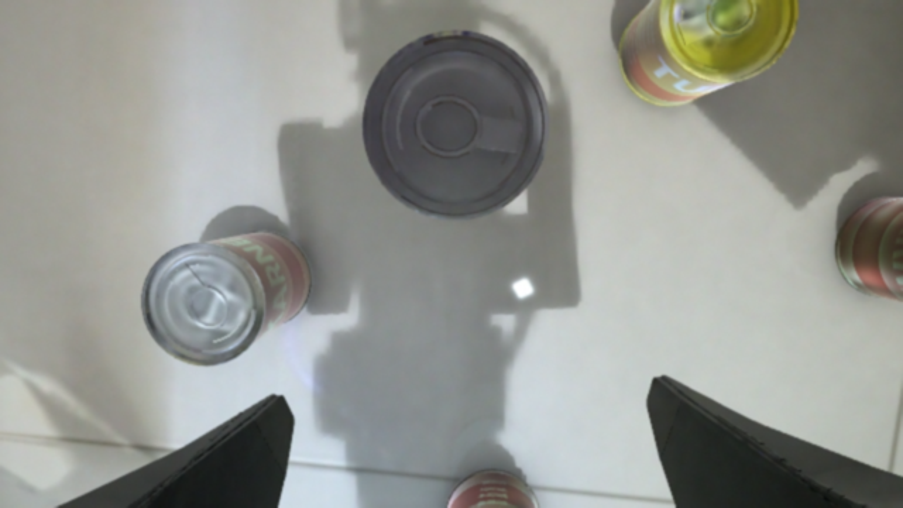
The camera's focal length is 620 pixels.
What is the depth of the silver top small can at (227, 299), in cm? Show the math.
Physical size ≈ 5.1 cm
Edge pixels: (217, 239), (238, 355)
Size in the image = √((238 − 217)² + (355 − 239)²) = 118 px
Distance from the camera = focal length × physical size / size in the image = 620 × 5.1 / 118 = 26.8 cm
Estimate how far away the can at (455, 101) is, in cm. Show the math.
Physical size ≈ 5.4 cm
Edge pixels: (455, 29), (455, 219)
Size in the image = 219 − 29 = 190 px
Distance from the camera = focal length × physical size / size in the image = 620 × 5.4 / 190 = 17.6 cm
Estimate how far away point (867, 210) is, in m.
0.317
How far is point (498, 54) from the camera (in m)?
0.178
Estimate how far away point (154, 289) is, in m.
0.270
